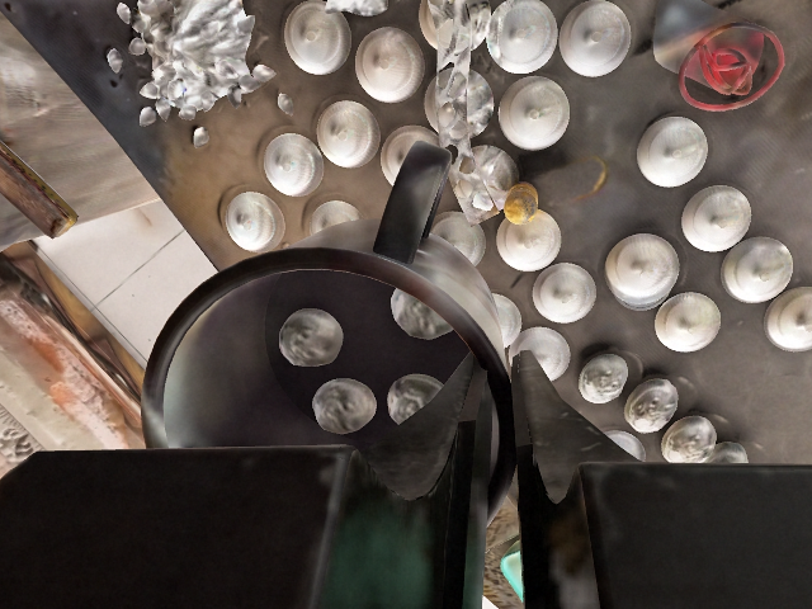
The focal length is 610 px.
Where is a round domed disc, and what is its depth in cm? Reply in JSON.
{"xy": [381, 58], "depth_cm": 24.4}
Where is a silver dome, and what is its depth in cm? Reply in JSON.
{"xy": [687, 437], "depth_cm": 28.3}
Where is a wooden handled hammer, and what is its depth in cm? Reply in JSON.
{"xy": [47, 207], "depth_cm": 44.4}
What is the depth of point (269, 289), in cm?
17.8
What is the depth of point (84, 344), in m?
1.190
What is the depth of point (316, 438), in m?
0.188
